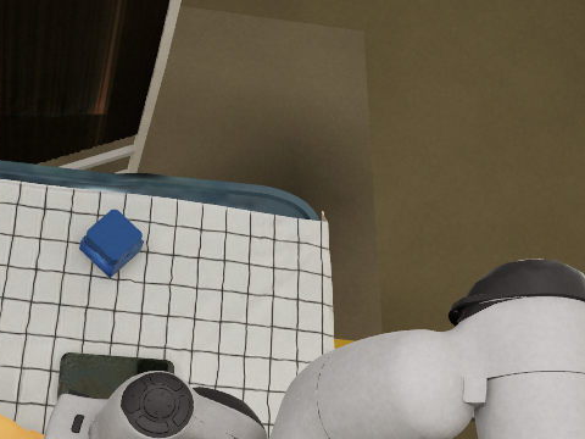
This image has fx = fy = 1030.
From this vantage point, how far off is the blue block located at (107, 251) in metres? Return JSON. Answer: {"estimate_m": 1.41}
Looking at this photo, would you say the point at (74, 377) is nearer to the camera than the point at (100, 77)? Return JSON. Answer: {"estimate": true}
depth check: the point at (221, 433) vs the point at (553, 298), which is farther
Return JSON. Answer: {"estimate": "point at (221, 433)"}
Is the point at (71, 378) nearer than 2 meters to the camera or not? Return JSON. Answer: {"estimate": true}
